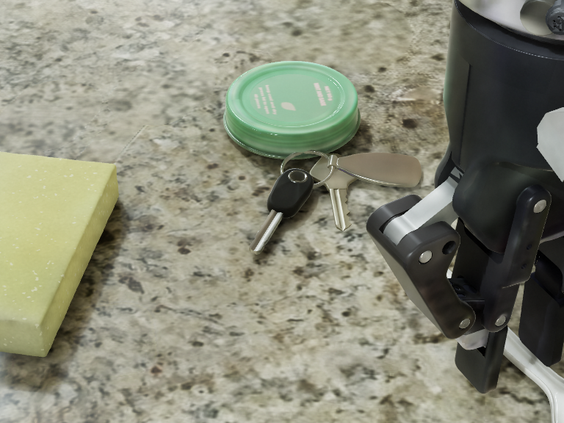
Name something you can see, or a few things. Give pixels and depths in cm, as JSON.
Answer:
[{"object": "keys", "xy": [360, 166], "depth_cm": 67.7}]

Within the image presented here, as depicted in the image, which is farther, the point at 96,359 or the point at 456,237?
the point at 96,359

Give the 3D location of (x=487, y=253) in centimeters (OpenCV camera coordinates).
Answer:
(7.7, 1.6, 50.8)

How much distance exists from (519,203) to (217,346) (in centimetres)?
16.6

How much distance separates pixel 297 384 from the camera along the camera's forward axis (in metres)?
0.570

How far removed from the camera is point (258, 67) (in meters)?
0.726

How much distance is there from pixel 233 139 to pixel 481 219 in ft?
0.788

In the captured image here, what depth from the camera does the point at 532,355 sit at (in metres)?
0.575

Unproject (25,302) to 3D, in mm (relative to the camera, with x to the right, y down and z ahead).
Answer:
(-110, 39, 580)

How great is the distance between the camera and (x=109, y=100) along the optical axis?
732 mm

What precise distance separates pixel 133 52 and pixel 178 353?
24.2cm

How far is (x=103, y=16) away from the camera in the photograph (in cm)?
79.9

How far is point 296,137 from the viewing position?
2.227 feet

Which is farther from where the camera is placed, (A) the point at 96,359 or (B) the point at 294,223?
(B) the point at 294,223

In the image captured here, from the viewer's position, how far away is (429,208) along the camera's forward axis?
47.9 centimetres

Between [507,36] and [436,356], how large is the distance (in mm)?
187

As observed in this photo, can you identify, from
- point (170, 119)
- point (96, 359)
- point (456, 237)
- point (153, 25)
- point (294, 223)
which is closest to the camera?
point (456, 237)

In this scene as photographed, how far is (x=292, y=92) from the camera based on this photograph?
70.9 cm
